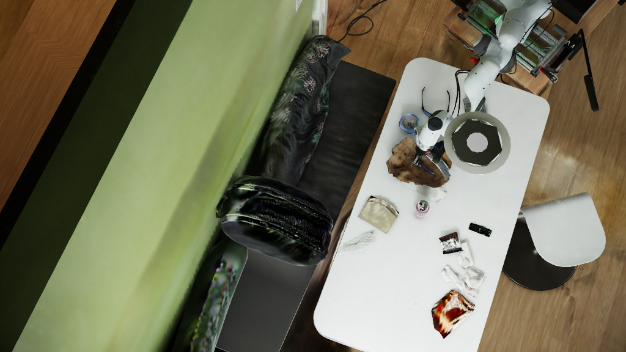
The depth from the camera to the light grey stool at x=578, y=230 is four hundred fifty-four centimetres.
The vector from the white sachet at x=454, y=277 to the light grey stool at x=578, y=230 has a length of seventy-six centimetres.
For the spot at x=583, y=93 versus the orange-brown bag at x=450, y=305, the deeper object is the spot at x=583, y=93.
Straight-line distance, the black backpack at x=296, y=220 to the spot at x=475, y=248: eighty-seven centimetres.
